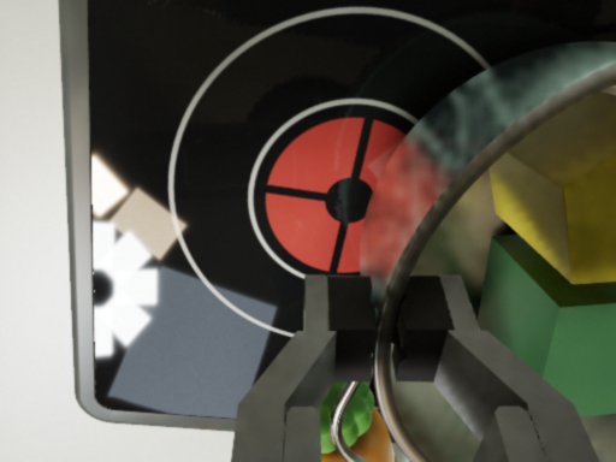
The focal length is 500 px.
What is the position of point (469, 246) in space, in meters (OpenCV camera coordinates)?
(0.050, 0.005, 0.155)

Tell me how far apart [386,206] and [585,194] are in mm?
42

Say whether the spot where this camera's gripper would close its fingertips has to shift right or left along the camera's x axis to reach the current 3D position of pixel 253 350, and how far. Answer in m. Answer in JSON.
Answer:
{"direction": "left", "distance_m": 0.035}

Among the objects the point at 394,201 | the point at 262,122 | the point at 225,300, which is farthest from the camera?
the point at 225,300

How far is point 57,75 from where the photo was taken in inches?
5.30

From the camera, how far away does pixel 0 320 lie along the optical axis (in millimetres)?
168

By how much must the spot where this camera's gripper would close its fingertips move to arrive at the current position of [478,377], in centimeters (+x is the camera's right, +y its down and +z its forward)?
(1.5, 1.3, -2.4)

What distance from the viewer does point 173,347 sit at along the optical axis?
174 mm

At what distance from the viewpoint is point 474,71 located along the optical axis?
138 mm

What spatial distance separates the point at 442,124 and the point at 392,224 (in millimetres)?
26

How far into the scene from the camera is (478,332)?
9.7 cm

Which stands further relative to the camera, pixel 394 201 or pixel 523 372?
pixel 394 201

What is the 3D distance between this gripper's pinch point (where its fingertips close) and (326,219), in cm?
4.2

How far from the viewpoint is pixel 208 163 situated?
0.475 ft

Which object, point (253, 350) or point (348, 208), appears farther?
point (253, 350)

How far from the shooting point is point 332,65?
135mm

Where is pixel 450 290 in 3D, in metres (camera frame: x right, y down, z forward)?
(0.030, 0.013, 0.106)

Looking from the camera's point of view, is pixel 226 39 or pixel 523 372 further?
pixel 226 39

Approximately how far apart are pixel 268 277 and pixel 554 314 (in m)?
0.083

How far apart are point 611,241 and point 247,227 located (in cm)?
9.6

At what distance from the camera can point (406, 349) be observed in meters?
0.102

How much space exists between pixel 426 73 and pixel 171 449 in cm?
16.8

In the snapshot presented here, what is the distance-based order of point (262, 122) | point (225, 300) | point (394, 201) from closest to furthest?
point (394, 201), point (262, 122), point (225, 300)

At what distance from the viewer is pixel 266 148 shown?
14.4cm

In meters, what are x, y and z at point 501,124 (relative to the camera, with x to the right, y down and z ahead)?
(0.036, -0.020, 0.095)

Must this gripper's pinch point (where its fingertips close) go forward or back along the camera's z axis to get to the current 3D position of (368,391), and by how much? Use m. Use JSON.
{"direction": "forward", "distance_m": 0.038}
